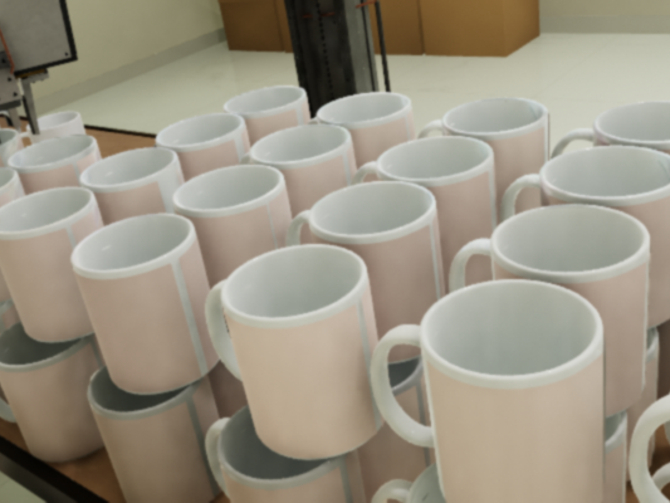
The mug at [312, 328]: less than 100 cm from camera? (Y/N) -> Y
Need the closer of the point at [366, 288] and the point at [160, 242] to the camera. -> the point at [366, 288]
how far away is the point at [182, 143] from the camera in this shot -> 75.3 cm
